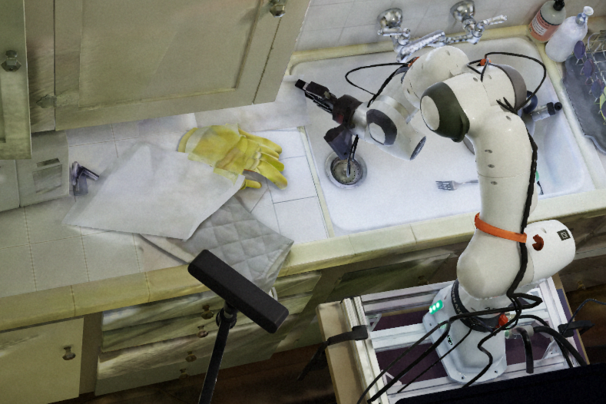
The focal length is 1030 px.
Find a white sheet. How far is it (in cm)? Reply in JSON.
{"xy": [156, 207], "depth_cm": 228.8}
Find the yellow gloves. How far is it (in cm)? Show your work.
Position in the image: (223, 157)
Edges: (190, 129), (287, 182)
Span in the image = √((287 − 190)² + (182 − 129)²) = 111 px
Real span ≈ 26.1 cm
Depth = focal length × real span ÷ span in the image = 1030 × 26.1 ÷ 111 = 242.2 cm
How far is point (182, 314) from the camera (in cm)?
240.3
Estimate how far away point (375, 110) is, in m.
2.332
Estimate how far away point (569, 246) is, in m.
2.019
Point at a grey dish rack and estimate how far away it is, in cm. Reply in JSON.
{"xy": [595, 75], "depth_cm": 268.3}
